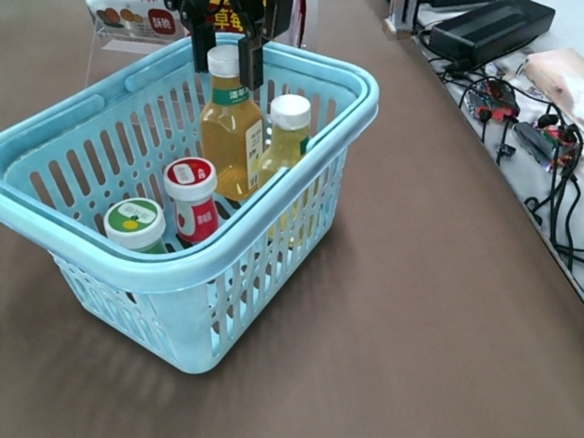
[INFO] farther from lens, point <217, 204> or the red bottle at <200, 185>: Point <217, 204>
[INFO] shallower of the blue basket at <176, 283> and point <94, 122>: The blue basket at <176, 283>
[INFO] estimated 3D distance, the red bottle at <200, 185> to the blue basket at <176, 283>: 22 centimetres
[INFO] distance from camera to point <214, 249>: 30 centimetres
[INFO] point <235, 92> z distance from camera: 49 centimetres
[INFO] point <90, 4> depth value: 70 centimetres
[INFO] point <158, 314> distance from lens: 37 centimetres
